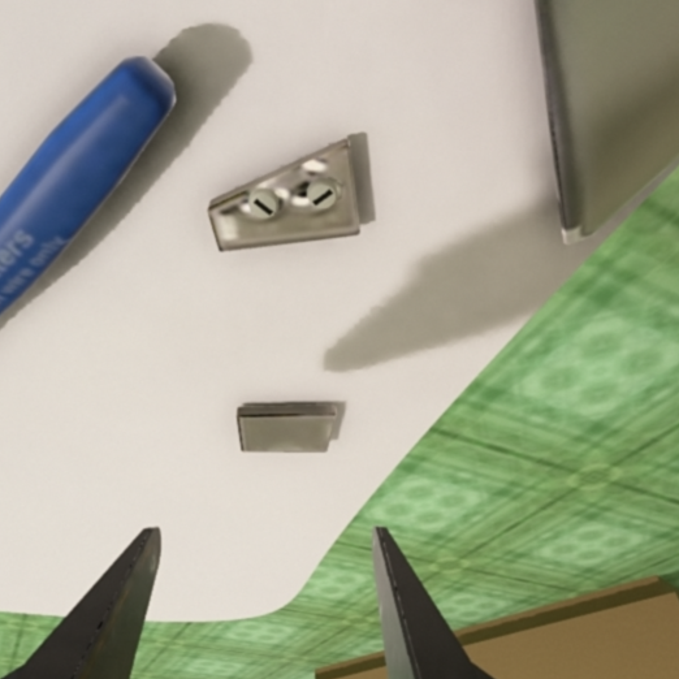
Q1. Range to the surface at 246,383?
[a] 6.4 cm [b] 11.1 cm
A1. b

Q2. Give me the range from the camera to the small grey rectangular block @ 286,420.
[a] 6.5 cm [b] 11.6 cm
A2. b

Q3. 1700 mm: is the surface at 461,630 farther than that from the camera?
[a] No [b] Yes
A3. a

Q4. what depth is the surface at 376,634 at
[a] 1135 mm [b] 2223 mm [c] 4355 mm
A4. a

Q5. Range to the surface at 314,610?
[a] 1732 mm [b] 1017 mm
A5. b

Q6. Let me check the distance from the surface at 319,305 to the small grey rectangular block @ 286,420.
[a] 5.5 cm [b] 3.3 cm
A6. b

